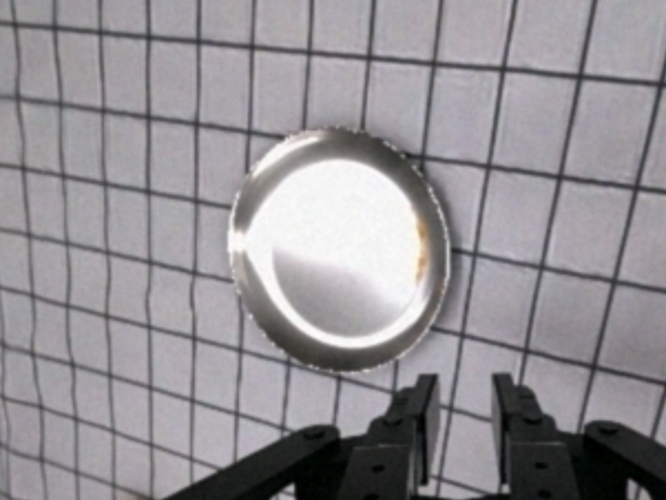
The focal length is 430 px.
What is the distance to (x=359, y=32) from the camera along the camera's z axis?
0.258 m

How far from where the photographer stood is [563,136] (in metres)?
0.198

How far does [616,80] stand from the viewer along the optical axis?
0.597 feet

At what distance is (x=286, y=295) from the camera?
0.298 meters

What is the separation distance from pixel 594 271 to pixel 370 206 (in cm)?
13.1

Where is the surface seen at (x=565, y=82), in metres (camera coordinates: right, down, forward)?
(0.116, -0.083, 0.196)

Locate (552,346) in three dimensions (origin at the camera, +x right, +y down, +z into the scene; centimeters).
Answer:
(11.8, 5.1, 20.3)

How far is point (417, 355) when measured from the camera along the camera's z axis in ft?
0.825

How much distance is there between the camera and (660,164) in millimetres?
171

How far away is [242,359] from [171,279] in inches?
2.92

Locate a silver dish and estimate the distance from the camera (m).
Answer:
(308, 246), 0.285 m

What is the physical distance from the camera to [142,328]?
373 millimetres

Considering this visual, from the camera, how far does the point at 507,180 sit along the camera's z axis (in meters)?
0.214

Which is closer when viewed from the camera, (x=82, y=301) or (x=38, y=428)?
(x=82, y=301)

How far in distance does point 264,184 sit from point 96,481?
301mm

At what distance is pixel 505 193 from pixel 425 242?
0.052 m

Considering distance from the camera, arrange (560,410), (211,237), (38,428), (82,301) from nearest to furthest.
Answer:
1. (560,410)
2. (211,237)
3. (82,301)
4. (38,428)

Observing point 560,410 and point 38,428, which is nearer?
point 560,410
